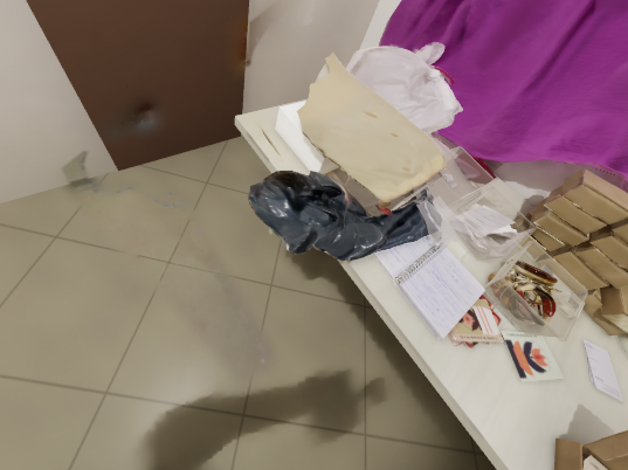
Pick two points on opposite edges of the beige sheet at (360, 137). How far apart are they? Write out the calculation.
Actual span ≈ 13.1 cm
Edge pixels: (335, 163), (392, 106)
Span in pixels = √((392 - 335)² + (163 - 106)²) = 81 px
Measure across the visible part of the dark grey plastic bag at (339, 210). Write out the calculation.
Actual span ≈ 12.7 cm
Edge pixels: (334, 256), (343, 185)
Span in pixels = √((343 - 334)² + (256 - 185)²) = 72 px
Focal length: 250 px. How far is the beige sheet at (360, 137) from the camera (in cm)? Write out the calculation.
Distance from the camera = focal length × actual span / span in pixels = 250 × 13.1 / 81 = 40.4 cm
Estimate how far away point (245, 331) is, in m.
0.996
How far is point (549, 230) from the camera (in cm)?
49.2
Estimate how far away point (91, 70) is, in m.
0.865
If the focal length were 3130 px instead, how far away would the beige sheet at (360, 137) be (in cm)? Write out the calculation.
Distance from the camera = focal length × actual span / span in pixels = 3130 × 13.1 / 81 = 506.2 cm
